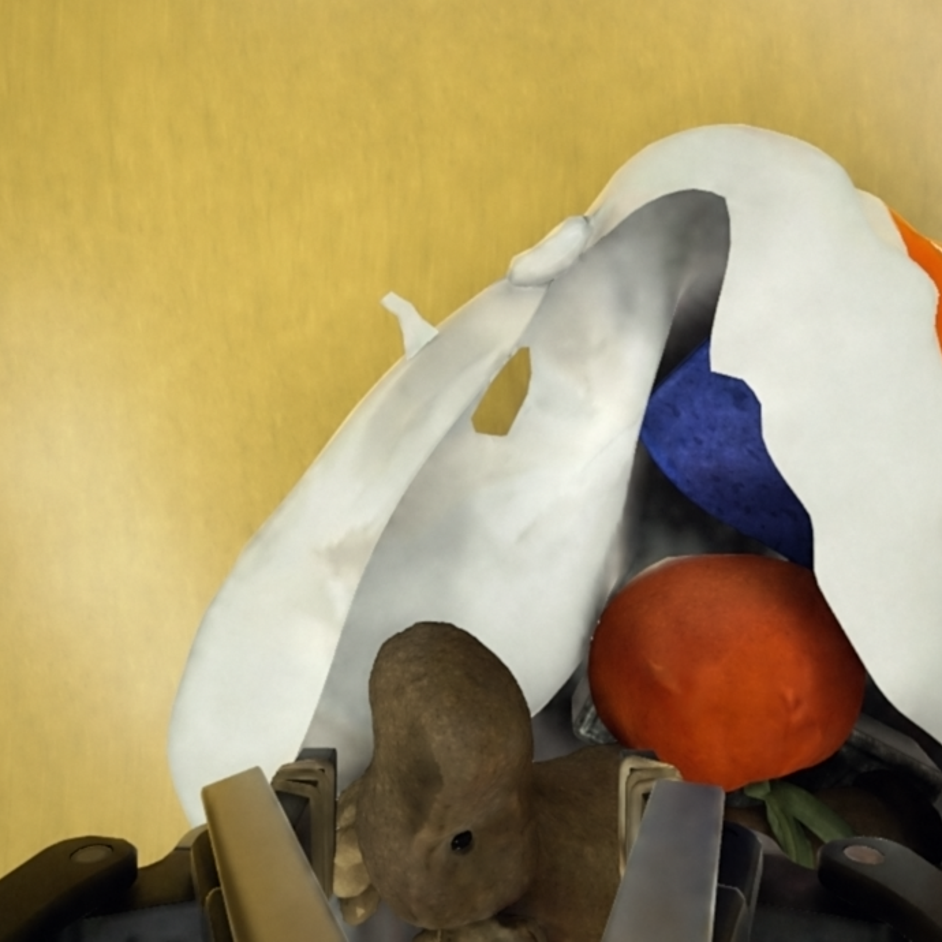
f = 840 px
Looking down the gripper's axis, the fingertips are behind the spot at (178, 120) by 152 millimeters.
Before approaching the spot at (178, 120), the arm must first move 119 millimeters left and 200 millimeters up.
